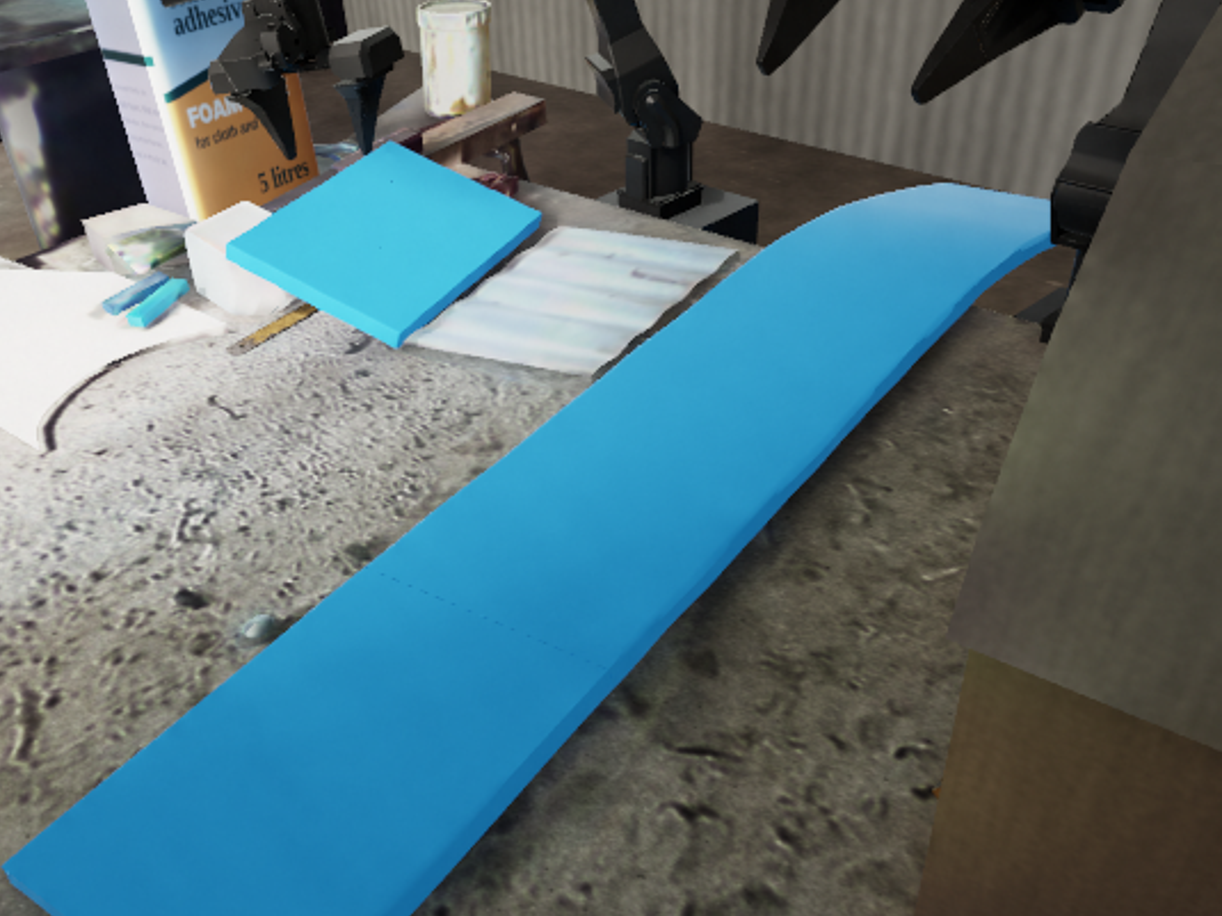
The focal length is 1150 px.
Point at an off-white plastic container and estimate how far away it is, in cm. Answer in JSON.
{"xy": [457, 51], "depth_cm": 136.6}
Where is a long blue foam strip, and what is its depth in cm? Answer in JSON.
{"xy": [718, 421], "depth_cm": 81.7}
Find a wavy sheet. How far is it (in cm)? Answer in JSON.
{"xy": [585, 284], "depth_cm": 104.2}
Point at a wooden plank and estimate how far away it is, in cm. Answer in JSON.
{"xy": [485, 126], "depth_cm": 135.5}
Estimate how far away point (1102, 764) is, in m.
0.33
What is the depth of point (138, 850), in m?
0.57
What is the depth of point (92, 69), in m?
2.60
